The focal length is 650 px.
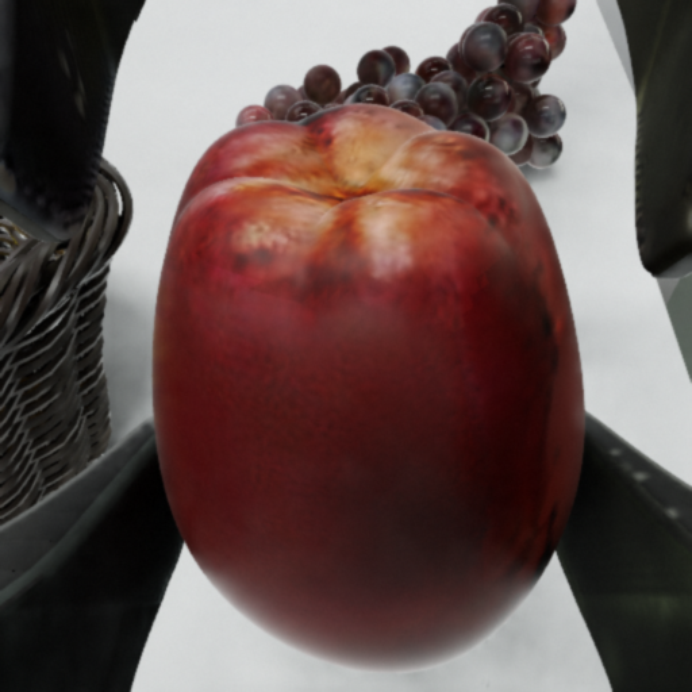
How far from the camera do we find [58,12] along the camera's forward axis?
0.319 ft

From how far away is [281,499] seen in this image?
0.076m

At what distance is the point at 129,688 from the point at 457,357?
0.242 ft

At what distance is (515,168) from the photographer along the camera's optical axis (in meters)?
0.080

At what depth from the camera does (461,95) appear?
0.283 meters

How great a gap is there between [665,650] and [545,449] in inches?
1.19

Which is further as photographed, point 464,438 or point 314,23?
point 314,23

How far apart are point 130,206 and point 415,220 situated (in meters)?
0.122

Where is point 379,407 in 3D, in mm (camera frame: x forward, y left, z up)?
(68, -3, -6)

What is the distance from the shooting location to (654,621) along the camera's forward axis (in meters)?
0.085

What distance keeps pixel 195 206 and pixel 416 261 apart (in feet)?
0.092

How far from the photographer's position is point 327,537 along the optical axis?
0.252 feet

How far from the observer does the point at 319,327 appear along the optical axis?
0.219ft

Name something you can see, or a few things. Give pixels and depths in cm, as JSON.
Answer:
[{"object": "dark red fruit", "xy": [389, 306], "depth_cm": 6.5}]

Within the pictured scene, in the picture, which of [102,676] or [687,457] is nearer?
[102,676]

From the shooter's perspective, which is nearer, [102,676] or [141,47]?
[102,676]

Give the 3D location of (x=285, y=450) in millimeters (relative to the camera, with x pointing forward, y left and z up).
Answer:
(73, 7, -12)

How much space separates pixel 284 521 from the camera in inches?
3.06
